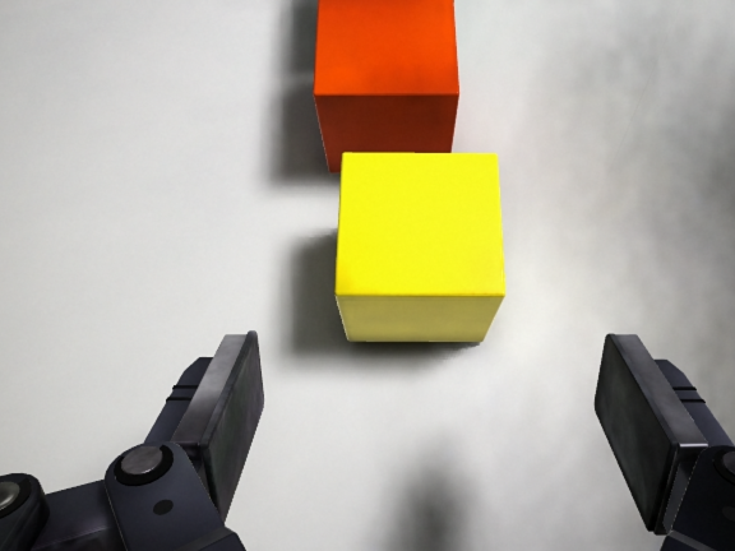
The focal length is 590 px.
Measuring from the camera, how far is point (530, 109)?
0.252m

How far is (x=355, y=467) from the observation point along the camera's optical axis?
0.200 meters

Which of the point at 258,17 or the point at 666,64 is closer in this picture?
the point at 666,64

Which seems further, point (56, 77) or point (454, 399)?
point (56, 77)

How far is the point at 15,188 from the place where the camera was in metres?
0.249

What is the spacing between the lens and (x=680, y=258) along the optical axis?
223mm

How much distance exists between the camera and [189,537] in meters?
0.081

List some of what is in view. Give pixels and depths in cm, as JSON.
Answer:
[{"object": "yellow block", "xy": [392, 287], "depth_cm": 17.1}]

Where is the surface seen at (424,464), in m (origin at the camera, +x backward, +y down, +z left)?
(-0.199, 0.064, -0.019)

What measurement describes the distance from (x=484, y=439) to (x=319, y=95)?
12.9 centimetres

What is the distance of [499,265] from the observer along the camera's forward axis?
0.172 metres

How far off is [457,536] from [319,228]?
0.122m

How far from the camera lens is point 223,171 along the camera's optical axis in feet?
0.812

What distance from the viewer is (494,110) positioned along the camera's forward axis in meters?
0.253

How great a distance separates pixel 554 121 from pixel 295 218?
0.117 m

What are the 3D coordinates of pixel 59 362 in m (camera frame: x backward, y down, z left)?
(-0.220, 0.031, 0.111)

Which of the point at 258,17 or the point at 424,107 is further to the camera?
the point at 258,17

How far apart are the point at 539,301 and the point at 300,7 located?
6.97 inches
